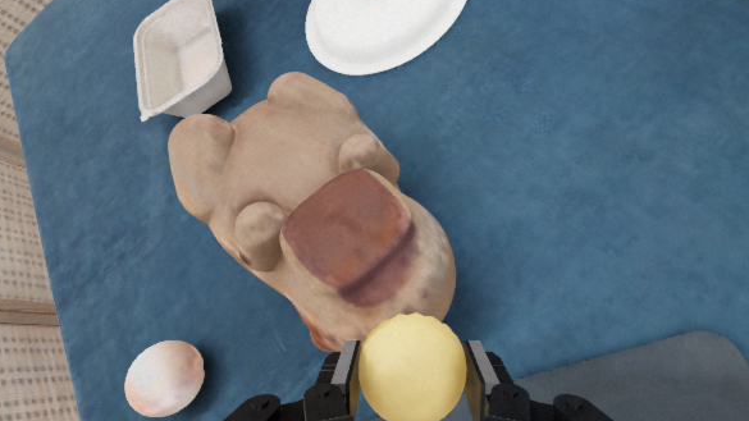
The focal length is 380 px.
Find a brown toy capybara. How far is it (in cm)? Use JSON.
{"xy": [272, 215], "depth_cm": 21.4}
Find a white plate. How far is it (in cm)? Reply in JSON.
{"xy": [354, 15], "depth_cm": 41.2}
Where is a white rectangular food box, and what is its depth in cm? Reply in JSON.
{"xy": [185, 81], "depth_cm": 51.2}
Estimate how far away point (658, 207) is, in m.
0.267
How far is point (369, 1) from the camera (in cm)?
41.1
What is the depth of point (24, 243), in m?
0.829
